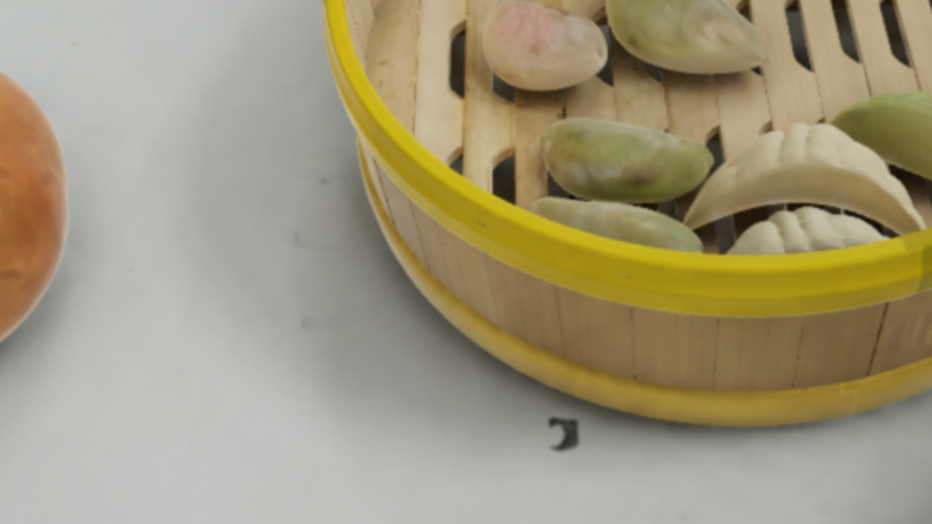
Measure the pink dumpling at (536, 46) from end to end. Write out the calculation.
Physical size ~ 3.6 cm
Edges: (483, 33), (603, 64)
Size in the image = sqrt((603 - 483)**2 + (64 - 33)**2) = 124 px
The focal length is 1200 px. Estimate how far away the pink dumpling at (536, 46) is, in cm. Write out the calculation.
Depth = focal length * physical size / size in the image = 1200 * 3.6 / 124 = 34.8 cm
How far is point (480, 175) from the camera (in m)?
0.322
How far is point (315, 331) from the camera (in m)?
0.329
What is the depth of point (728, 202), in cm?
28.9
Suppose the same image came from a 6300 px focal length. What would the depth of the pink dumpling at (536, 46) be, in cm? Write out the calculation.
Depth = focal length * physical size / size in the image = 6300 * 3.6 / 124 = 182.9 cm
